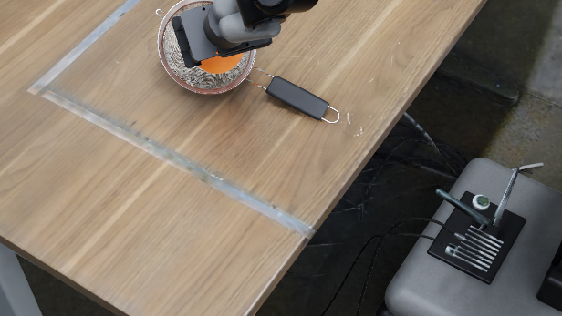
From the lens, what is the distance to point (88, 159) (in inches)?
45.53

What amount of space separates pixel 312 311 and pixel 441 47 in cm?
88.8

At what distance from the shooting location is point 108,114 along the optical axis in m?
1.21

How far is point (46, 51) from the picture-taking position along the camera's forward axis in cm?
128.9

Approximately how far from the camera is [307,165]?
3.777 feet

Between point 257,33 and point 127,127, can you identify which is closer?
point 257,33

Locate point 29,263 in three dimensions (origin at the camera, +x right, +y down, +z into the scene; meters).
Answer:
(-0.607, 0.256, 2.074)

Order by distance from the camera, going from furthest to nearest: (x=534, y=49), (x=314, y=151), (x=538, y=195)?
(x=534, y=49)
(x=538, y=195)
(x=314, y=151)

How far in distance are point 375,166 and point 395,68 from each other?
1.01m

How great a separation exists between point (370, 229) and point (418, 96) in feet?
1.59

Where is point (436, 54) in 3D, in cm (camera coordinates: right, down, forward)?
(23.3, -15.6, 128.6)

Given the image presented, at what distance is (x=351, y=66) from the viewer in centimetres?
127.0

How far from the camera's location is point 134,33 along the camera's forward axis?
1315mm

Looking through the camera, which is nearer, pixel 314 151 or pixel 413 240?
pixel 314 151

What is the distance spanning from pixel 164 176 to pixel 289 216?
17.8cm

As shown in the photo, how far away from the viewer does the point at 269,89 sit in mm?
1209

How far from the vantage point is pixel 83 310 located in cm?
199.4

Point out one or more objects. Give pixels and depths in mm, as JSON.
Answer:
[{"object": "silver sieve", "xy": [307, 99], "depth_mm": 1204}]
